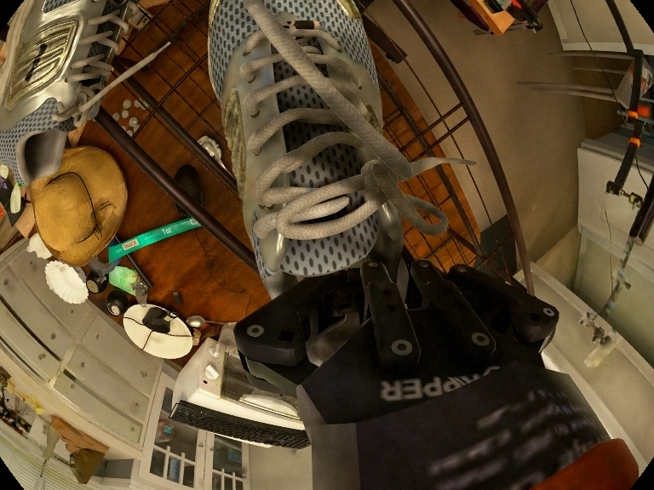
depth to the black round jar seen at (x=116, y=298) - 54.1 centimetres
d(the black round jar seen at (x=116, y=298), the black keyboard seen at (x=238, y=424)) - 46.2 centimetres
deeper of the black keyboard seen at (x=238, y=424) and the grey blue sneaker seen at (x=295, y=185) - the black keyboard
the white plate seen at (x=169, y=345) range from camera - 68.6 centimetres
